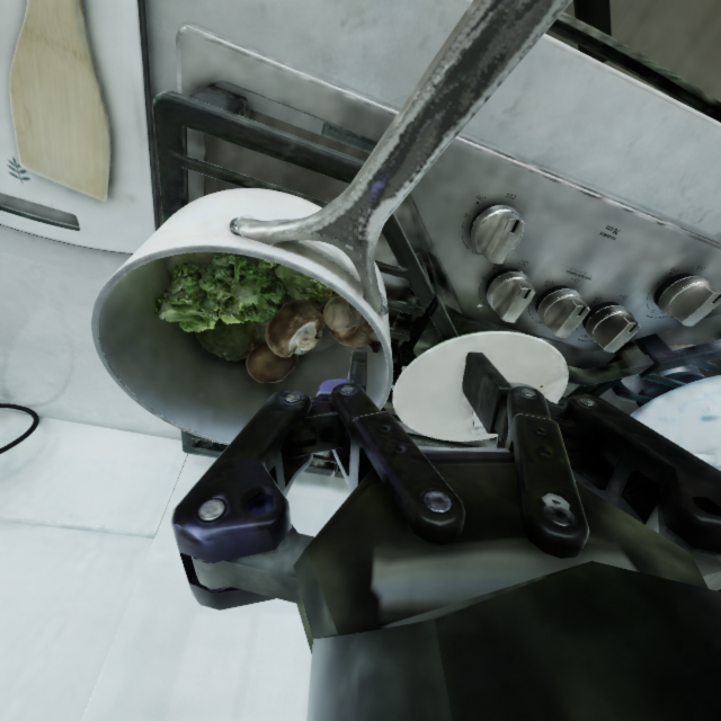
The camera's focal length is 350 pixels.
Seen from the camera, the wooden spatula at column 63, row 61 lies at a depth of twenty-four centimetres.
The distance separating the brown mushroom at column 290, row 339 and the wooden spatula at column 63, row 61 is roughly twenty-four centimetres.
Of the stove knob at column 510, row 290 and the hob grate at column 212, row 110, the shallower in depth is the hob grate.
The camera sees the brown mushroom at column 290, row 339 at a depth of twenty-nine centimetres.
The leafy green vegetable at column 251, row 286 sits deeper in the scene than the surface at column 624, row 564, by twenty-one centimetres.
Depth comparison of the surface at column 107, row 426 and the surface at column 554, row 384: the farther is the surface at column 107, row 426.
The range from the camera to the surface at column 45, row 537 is forty-eight centimetres.
